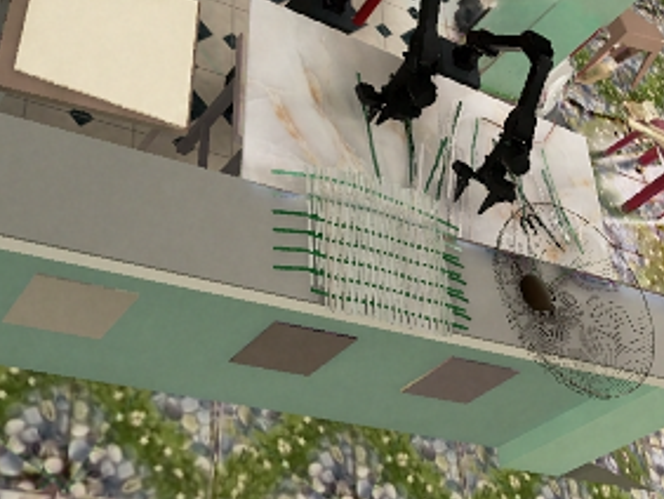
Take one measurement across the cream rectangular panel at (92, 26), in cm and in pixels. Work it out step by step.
True size ≈ 40.0 cm
Edge pixels: (28, 5), (192, 61)
Apparent size = sqrt((192 - 28)^2 + (61 - 5)^2) = 173 px
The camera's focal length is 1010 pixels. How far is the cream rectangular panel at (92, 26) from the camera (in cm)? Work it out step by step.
Depth = focal length * true size / apparent size = 1010 * 40.0 / 173 = 233.5 cm
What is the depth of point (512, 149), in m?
2.555
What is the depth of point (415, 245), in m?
2.327
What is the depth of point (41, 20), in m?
2.286
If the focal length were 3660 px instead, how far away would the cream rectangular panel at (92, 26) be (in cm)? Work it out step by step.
Depth = focal length * true size / apparent size = 3660 * 40.0 / 173 = 846.2 cm
